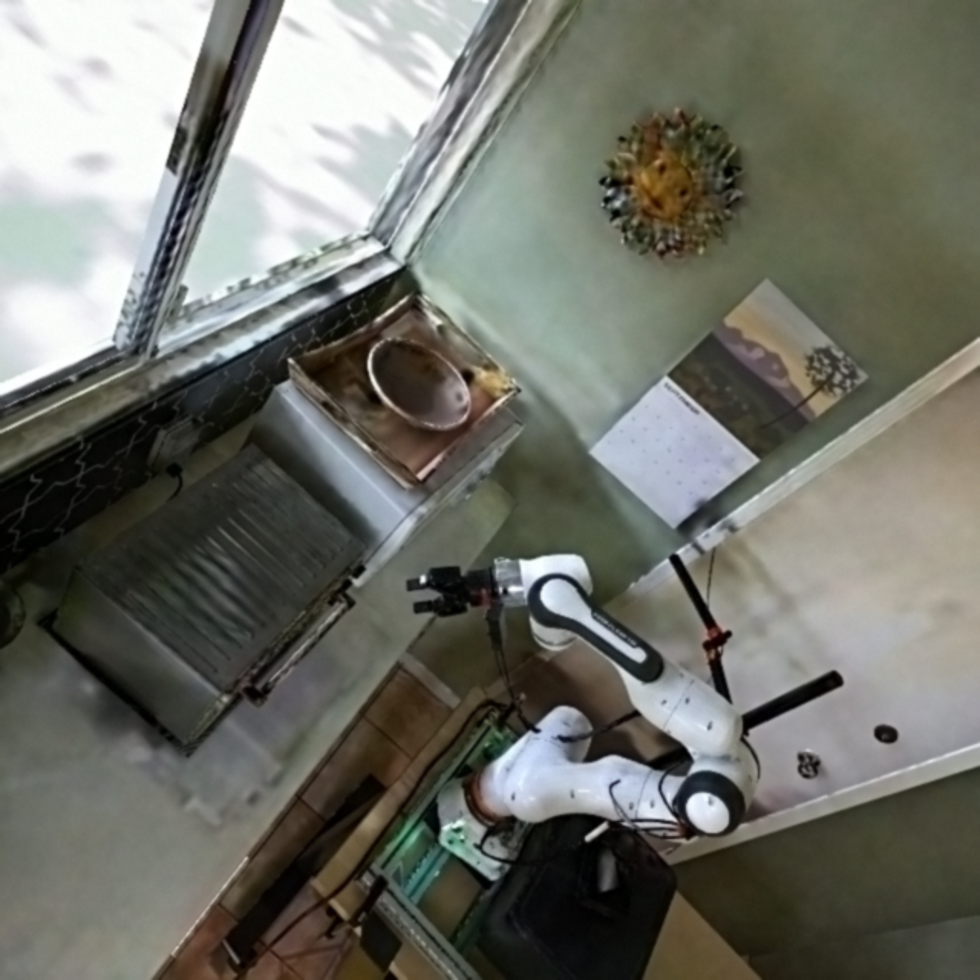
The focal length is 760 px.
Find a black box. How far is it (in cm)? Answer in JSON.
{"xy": [616, 878], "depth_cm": 155.1}
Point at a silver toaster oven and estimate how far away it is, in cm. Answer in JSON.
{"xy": [259, 558], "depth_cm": 133.5}
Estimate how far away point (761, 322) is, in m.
1.64
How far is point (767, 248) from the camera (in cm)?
156.9
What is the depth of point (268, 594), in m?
1.30
